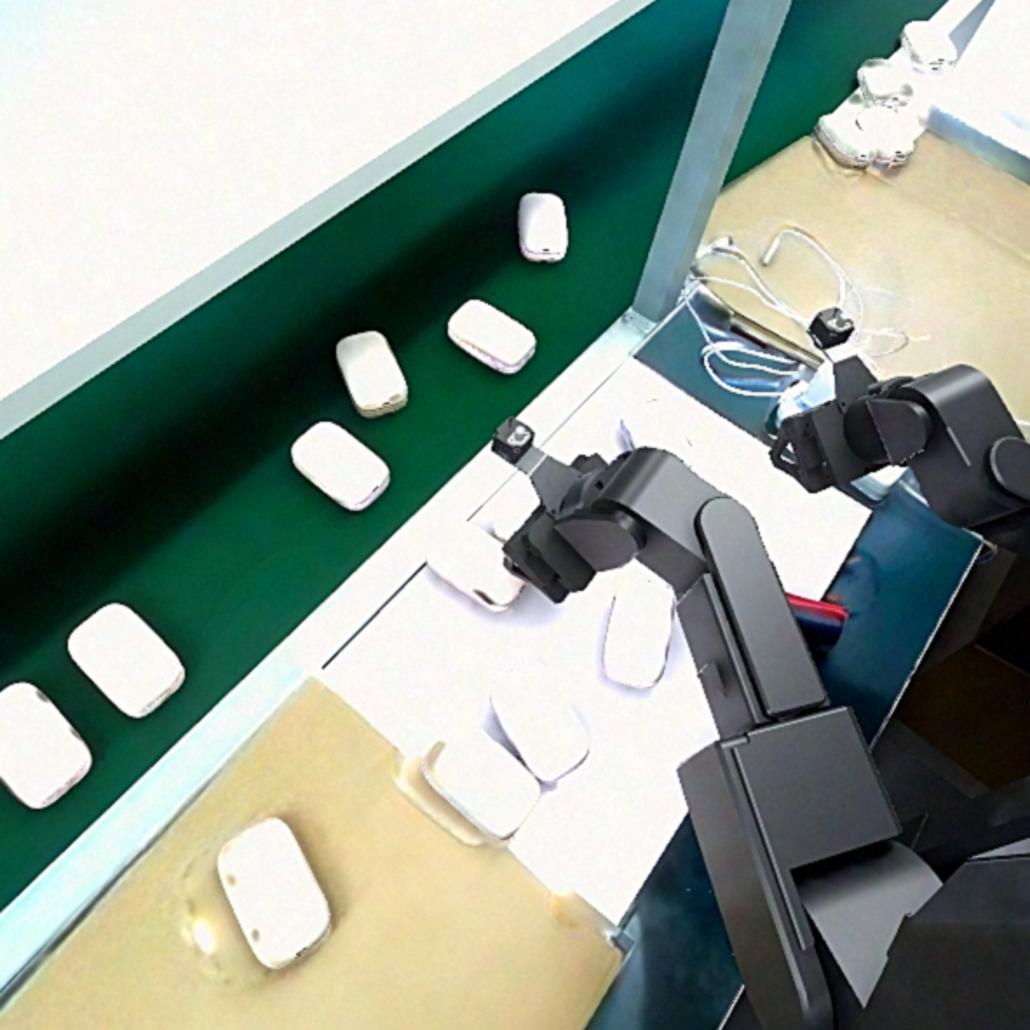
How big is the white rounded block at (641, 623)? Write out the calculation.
Physical size ≈ 9.2 cm
Opposite edges: (630, 681), (650, 582)
Size in pixels = sqrt((650 - 630)^2 + (681 - 582)^2) = 101 px
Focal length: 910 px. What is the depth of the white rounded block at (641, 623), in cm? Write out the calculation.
Depth = focal length * physical size / size in pixels = 910 * 9.2 / 101 = 82.9 cm
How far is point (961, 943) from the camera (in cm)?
38.7
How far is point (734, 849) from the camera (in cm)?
53.7
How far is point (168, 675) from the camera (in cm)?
74.3
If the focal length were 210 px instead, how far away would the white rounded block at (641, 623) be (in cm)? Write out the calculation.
Depth = focal length * physical size / size in pixels = 210 * 9.2 / 101 = 19.1 cm
